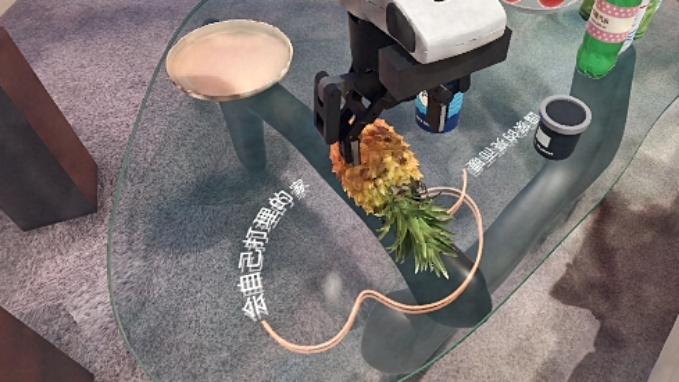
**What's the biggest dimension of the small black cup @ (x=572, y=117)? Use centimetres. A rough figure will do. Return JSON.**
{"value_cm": 9}

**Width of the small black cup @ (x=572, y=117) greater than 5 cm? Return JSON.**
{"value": true}

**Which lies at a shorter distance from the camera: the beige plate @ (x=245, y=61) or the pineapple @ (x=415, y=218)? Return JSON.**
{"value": "pineapple"}

